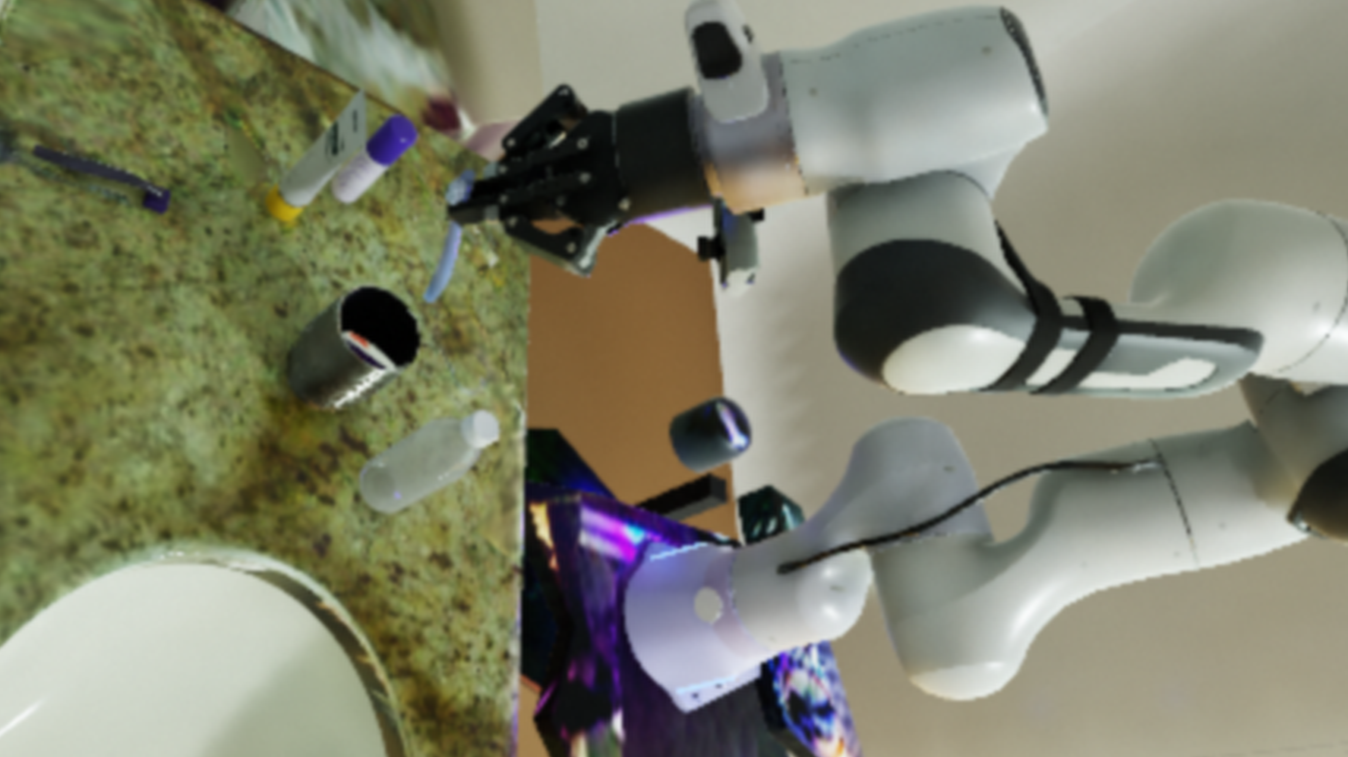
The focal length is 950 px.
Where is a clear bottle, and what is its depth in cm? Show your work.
Location: (415, 455)
Edges: (403, 438), (434, 491)
Span in pixels = sqrt((434 - 403)^2 + (491 - 438)^2) = 61 px
Actual span: about 5.1 cm
Depth = focal length * actual span / span in pixels = 950 * 5.1 / 61 = 79.4 cm
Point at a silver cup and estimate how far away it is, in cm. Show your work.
Location: (364, 310)
Edges: (303, 400), (404, 299)
Span in pixels = sqrt((404 - 303)^2 + (400 - 299)^2) = 143 px
Actual span: about 12.1 cm
Depth = focal length * actual span / span in pixels = 950 * 12.1 / 143 = 80.4 cm
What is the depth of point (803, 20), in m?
2.201
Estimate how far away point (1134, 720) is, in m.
1.664
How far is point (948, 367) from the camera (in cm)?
52.4
